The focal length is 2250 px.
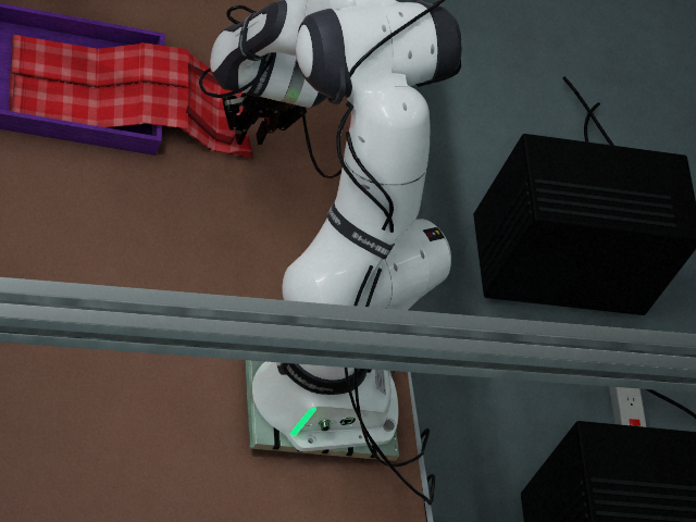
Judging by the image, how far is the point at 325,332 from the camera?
1904mm

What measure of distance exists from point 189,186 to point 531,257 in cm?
108.1

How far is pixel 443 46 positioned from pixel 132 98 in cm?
78.3

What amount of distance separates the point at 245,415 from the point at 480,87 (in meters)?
1.71

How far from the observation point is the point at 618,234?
4.36 metres

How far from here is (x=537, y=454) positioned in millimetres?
4370

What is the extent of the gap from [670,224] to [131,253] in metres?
1.37

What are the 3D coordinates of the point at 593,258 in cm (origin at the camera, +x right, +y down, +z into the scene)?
(48.4, -0.5, 442.7)

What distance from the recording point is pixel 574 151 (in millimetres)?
4427

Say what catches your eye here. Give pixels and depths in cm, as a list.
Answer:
- box (0, 13): 356.5 cm

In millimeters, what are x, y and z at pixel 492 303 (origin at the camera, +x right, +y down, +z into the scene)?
(291, 87, 4540)

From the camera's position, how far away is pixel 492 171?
4736 millimetres

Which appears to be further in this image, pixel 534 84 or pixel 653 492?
pixel 534 84

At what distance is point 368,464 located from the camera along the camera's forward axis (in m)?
3.34

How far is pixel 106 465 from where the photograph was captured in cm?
320.0

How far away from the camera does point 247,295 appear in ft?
11.28

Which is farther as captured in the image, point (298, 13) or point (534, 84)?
point (534, 84)

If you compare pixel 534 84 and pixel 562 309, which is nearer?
pixel 562 309
